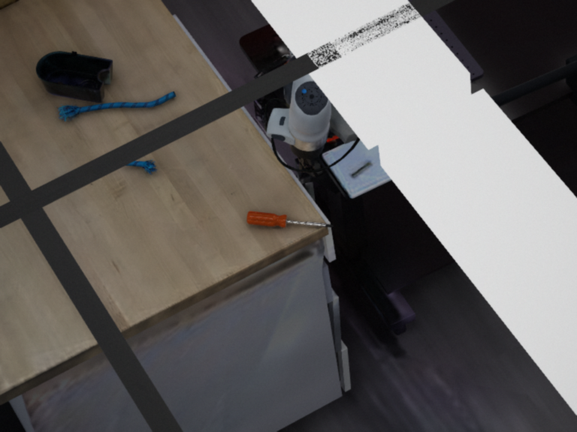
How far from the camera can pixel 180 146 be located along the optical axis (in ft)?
15.14

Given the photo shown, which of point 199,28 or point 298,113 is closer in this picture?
point 298,113

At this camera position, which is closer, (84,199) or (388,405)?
(84,199)

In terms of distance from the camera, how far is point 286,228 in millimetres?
4444

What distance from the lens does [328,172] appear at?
470.3 centimetres

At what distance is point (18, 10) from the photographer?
4926 mm

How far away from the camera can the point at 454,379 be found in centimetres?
516.7

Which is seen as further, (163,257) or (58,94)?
(58,94)

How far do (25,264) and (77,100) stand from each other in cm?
47.0

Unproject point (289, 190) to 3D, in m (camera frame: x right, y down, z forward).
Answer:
(0.003, -0.056, 4.504)

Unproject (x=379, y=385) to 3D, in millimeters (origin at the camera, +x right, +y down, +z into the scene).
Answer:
(234, 435, 5179)

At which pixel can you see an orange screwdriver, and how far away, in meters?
(280, 220), 4.427 meters

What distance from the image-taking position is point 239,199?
14.780 ft

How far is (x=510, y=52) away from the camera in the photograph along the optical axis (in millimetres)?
4859

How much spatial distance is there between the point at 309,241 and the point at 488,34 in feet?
2.63

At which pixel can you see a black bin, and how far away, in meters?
(73,74), 4.778 meters

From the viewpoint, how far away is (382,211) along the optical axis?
17.586ft

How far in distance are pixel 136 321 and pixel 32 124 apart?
0.63m

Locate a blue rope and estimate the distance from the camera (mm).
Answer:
[67,111], 4688 mm

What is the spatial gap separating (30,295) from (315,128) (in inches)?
29.00
